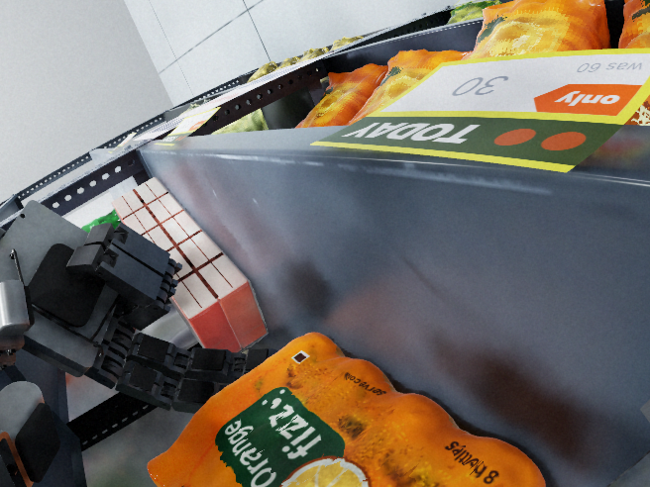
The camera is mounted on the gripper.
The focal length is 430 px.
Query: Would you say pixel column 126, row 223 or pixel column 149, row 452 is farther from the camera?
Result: pixel column 149, row 452
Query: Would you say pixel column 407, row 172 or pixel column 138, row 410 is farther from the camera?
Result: pixel column 138, row 410
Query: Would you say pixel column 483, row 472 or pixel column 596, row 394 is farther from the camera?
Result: pixel column 483, row 472
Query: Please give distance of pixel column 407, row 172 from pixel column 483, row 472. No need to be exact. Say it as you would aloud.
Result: thirteen centimetres
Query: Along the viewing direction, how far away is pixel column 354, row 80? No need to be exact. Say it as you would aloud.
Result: sixty-five centimetres
